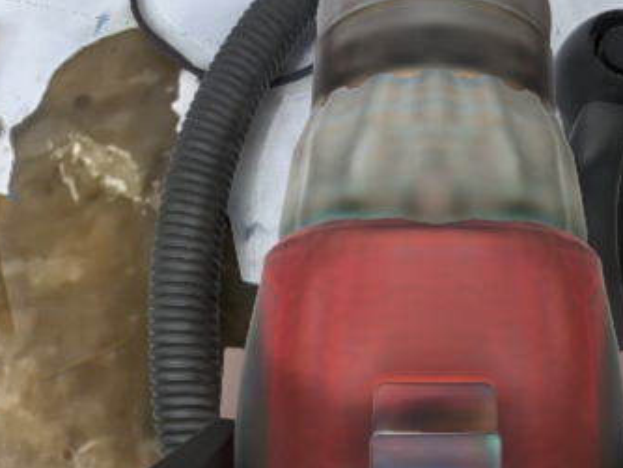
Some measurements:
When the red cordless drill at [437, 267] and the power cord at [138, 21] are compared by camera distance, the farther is the power cord.
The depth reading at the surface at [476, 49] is 0.096 metres.
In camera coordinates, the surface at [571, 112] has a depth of 0.345 metres.
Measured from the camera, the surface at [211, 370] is 0.358 metres away.
